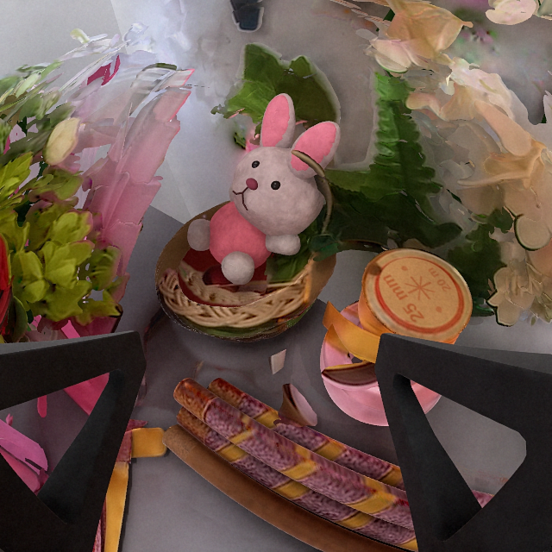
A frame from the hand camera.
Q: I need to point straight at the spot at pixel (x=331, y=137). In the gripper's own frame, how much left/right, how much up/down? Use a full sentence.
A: It's 38 mm right and 83 mm up in the gripper's frame.
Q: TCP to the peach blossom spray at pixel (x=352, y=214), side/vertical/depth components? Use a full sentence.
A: The fingertips will meet the peach blossom spray at pixel (x=352, y=214) after a gripper-frame move of 62 mm right, 36 mm up and 124 mm forward.
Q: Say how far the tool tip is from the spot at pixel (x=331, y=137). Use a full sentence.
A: Measured from the fingertips, the spot at pixel (x=331, y=137) is 126 mm away.
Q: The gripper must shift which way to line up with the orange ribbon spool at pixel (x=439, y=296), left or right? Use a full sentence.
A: To reach the orange ribbon spool, the hand has to go right.
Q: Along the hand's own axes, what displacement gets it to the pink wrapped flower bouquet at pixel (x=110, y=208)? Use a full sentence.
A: I can touch the pink wrapped flower bouquet at pixel (x=110, y=208) with my fingertips by moving 84 mm left, 46 mm up and 60 mm forward.
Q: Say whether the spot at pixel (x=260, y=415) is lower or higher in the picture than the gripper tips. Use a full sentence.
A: The spot at pixel (x=260, y=415) is lower in the picture.
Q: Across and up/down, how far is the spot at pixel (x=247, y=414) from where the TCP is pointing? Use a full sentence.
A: Aiming the tool tip at the spot at pixel (x=247, y=414) without moving forward requires 11 mm left and 74 mm down.
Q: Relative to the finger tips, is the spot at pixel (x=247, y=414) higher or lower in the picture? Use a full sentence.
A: In the picture, the spot at pixel (x=247, y=414) appears lower than the finger tips.
